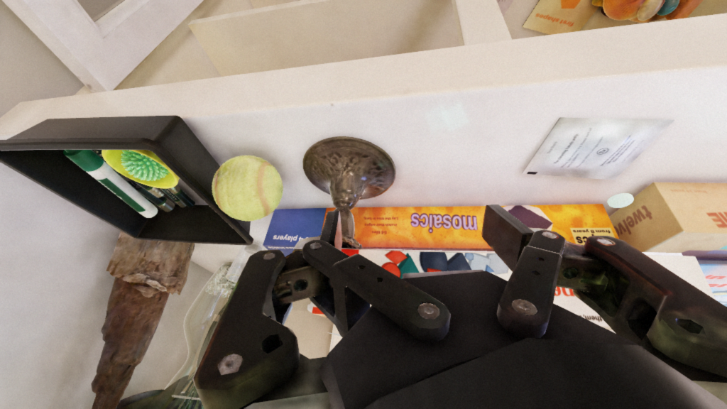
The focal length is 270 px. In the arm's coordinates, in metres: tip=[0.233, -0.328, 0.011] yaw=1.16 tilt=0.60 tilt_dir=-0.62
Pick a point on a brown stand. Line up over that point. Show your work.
Brown stand: pixel (350, 180)
Where the gripper would land: (409, 122)
Gap right in the image ~ -0.048 m
Gap up in the image ~ -0.049 m
Image right, in the arm's axes = (cos(yaw), sin(yaw)) = (cos(1.16), sin(1.16)) = (0.399, 0.917)
Image up, in the arm's axes = (-sin(yaw), cos(yaw)) = (-0.917, 0.399)
Move = gap right * image right + gap up * image up = -0.048 * (0.399, 0.917) + (-0.049) * (-0.917, 0.399) = (0.026, -0.064) m
New position = tip + move = (0.233, -0.328) + (0.026, -0.064) = (0.259, -0.392) m
Distance to move = sqrt(0.026**2 + (-0.064)**2) = 0.069 m
Lined up before moving (within 0.02 m)? 0.069 >= 0.02, so no
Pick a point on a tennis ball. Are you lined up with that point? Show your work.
Tennis ball: pixel (248, 196)
Where the gripper would land: (409, 122)
Gap right in the image ~ -0.135 m
Gap up in the image ~ -0.045 m
Image right, in the arm's axes = (cos(yaw), sin(yaw)) = (cos(1.16), sin(1.16)) = (0.399, 0.917)
Image up, in the arm's axes = (-sin(yaw), cos(yaw)) = (-0.917, 0.399)
Move = gap right * image right + gap up * image up = -0.135 * (0.399, 0.917) + (-0.045) * (-0.917, 0.399) = (-0.013, -0.142) m
New position = tip + move = (0.233, -0.328) + (-0.013, -0.142) = (0.220, -0.470) m
Distance to move = sqrt((-0.013)**2 + (-0.142)**2) = 0.143 m
Lined up (within 0.02 m)? 0.143 >= 0.02, so no
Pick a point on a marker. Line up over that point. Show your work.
Marker: pixel (111, 181)
Where the gripper would land: (409, 122)
Gap right in the image ~ -0.308 m
Gap up in the image ~ -0.074 m
Image right, in the arm's axes = (cos(yaw), sin(yaw)) = (cos(1.16), sin(1.16)) = (0.399, 0.917)
Image up, in the arm's axes = (-sin(yaw), cos(yaw)) = (-0.917, 0.399)
Move = gap right * image right + gap up * image up = -0.308 * (0.399, 0.917) + (-0.074) * (-0.917, 0.399) = (-0.055, -0.312) m
New position = tip + move = (0.233, -0.328) + (-0.055, -0.312) = (0.178, -0.640) m
Distance to move = sqrt((-0.055)**2 + (-0.312)**2) = 0.317 m
Lined up before moving (within 0.02 m)? 0.317 >= 0.02, so no
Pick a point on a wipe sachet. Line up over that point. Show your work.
Wipe sachet: pixel (562, 146)
Where the gripper would land: (409, 122)
Gap right in the image ~ 0.126 m
Gap up in the image ~ -0.013 m
Image right, in the arm's axes = (cos(yaw), sin(yaw)) = (cos(1.16), sin(1.16)) = (0.399, 0.917)
Image up, in the arm's axes = (-sin(yaw), cos(yaw)) = (-0.917, 0.399)
Move = gap right * image right + gap up * image up = 0.126 * (0.399, 0.917) + (-0.013) * (-0.917, 0.399) = (0.062, 0.110) m
New position = tip + move = (0.233, -0.328) + (0.062, 0.110) = (0.295, -0.218) m
Distance to move = sqrt(0.062**2 + 0.110**2) = 0.126 m
Lined up before moving (within 0.02 m)? 0.126 >= 0.02, so no
